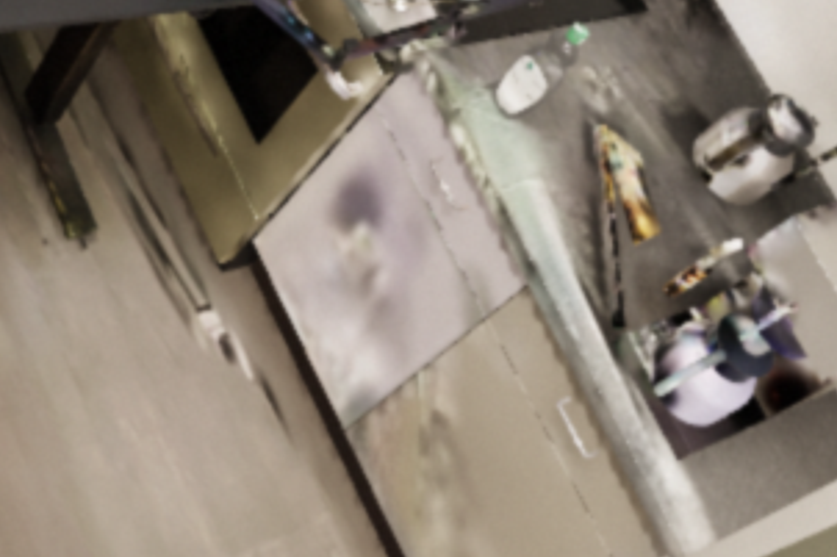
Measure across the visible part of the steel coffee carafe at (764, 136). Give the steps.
Actual span ~ 21.6 cm
Edges: (709, 185), (800, 105)
Apparent span = sqrt((800 - 709)**2 + (185 - 105)**2) = 121 px
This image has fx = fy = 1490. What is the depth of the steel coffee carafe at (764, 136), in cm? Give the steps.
Depth = focal length * actual span / apparent span = 1490 * 21.6 / 121 = 266.0 cm
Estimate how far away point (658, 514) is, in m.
2.370
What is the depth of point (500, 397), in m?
2.660
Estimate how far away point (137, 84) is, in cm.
335.8
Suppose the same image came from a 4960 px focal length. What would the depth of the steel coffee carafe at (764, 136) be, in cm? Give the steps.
Depth = focal length * actual span / apparent span = 4960 * 21.6 / 121 = 885.4 cm
